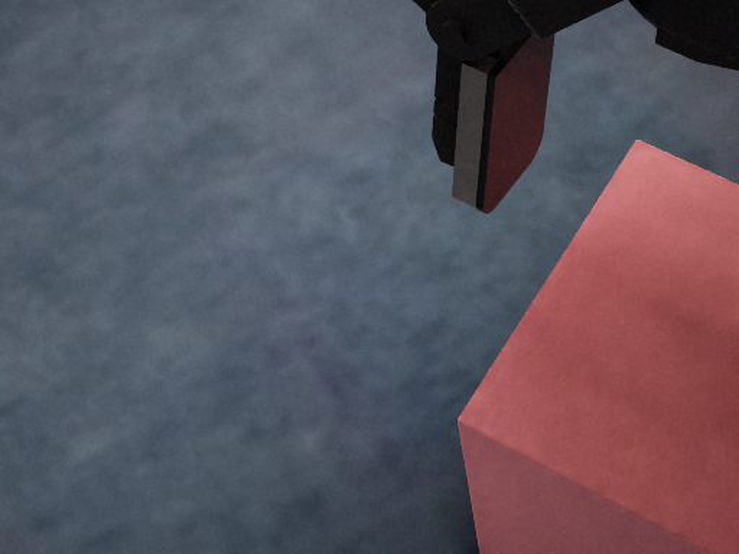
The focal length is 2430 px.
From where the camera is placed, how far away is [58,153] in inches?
22.56

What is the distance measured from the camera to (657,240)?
467mm

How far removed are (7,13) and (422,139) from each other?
11.0 cm

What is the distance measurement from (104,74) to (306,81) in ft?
0.16

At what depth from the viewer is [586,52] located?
0.57 meters

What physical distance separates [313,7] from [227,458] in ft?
0.39

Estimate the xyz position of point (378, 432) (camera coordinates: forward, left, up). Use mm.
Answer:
(530, -2, -34)

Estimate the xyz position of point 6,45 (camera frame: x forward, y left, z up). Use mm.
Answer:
(590, 88, 56)

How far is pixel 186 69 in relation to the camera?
581mm

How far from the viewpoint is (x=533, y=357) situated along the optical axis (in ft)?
1.50

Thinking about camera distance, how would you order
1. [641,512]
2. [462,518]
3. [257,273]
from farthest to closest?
[257,273], [462,518], [641,512]

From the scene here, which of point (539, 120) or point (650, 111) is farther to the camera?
point (650, 111)

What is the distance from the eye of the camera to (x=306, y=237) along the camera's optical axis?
0.56 m

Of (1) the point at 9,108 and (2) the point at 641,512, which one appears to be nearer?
(2) the point at 641,512

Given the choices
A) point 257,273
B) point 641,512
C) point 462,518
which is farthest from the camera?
point 257,273

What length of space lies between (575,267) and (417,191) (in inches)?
3.89

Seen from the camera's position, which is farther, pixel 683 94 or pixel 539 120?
pixel 683 94

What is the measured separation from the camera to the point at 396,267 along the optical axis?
1.802ft

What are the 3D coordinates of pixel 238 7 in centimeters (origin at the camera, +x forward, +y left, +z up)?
(58.9, 3.2, 6.5)

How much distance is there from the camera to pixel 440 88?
0.43 meters

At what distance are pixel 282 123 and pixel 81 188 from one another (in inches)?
1.94

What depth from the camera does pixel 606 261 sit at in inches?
18.33

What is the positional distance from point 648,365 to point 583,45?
14.0 cm
